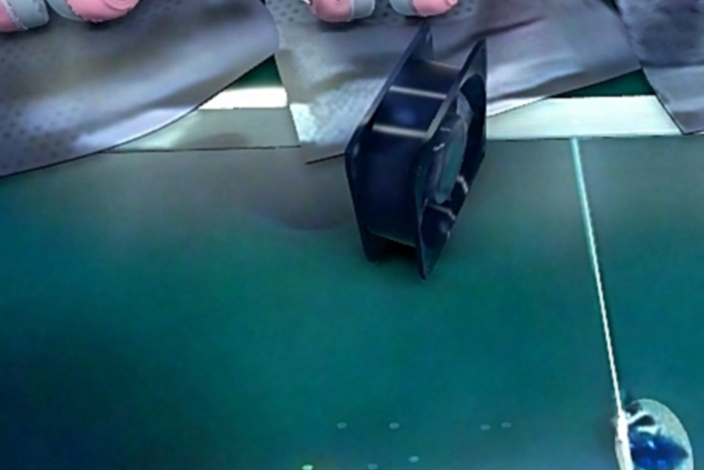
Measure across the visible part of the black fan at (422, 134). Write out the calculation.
Actual size ≈ 14.2 cm
Edges: (367, 257), (454, 66)
Apparent size = √((454 - 367)² + (257 - 66)²) = 210 px
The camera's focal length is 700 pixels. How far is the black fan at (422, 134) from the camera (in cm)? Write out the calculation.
Distance from the camera = focal length × actual size / apparent size = 700 × 14.2 / 210 = 47.3 cm
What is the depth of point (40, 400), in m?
0.442
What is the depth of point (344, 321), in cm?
46.8
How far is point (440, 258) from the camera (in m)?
0.495
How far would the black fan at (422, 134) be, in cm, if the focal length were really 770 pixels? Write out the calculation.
Distance from the camera = focal length × actual size / apparent size = 770 × 14.2 / 210 = 52.1 cm
